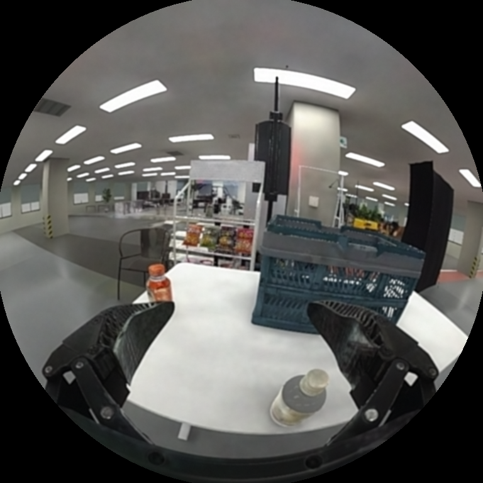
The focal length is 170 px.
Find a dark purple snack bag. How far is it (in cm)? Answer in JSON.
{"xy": [226, 231], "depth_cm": 151.0}
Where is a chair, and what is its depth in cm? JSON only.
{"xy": [141, 264], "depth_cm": 159.7}
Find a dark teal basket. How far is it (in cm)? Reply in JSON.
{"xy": [283, 304], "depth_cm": 48.1}
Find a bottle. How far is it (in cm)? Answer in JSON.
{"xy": [294, 404], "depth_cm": 12.8}
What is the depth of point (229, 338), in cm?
34.3
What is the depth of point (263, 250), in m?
0.35
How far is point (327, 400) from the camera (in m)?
0.18
